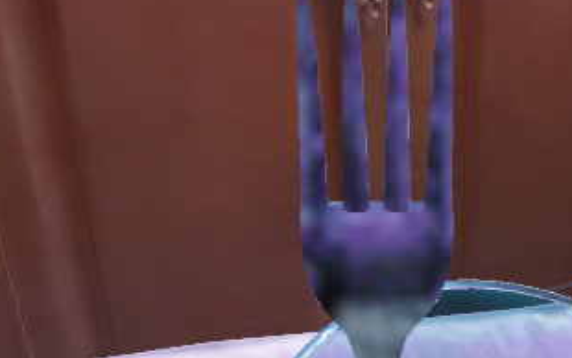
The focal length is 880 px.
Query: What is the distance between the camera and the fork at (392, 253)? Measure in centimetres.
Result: 15.1 cm
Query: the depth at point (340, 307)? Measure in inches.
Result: 6.1 in
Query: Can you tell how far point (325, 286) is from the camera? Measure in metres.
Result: 0.153 m
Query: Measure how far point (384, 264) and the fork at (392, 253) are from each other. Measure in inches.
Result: 0.1 in
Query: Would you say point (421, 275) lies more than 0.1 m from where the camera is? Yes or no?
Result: yes
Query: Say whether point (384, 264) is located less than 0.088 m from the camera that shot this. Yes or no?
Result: no
